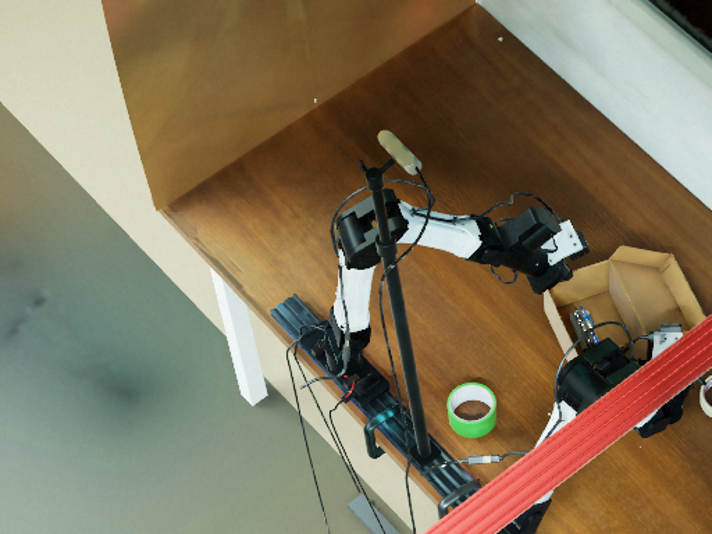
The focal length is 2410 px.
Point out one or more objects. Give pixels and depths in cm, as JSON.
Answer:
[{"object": "green tape roll", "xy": [460, 429], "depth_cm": 442.4}]

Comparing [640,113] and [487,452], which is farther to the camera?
[640,113]

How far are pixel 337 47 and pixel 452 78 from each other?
25.6 centimetres

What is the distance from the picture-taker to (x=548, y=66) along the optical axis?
4.934 meters

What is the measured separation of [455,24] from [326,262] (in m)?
0.649

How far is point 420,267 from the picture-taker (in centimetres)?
467.2

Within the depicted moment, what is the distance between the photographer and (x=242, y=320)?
515.0cm

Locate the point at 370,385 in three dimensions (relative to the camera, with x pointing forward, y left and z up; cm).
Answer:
(446.7, -2.7, -22.1)

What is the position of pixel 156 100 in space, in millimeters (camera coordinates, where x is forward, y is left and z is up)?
(4604, 382, 318)

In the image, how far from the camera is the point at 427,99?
16.119ft

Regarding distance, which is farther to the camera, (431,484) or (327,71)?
(327,71)

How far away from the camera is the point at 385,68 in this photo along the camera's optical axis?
4.970 meters

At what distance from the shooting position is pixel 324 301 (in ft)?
15.248

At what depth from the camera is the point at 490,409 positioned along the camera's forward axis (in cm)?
447.1

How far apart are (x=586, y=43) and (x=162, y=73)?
84.1 cm

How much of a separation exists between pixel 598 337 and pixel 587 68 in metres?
0.584

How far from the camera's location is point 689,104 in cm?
451.3

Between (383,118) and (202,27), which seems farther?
(383,118)
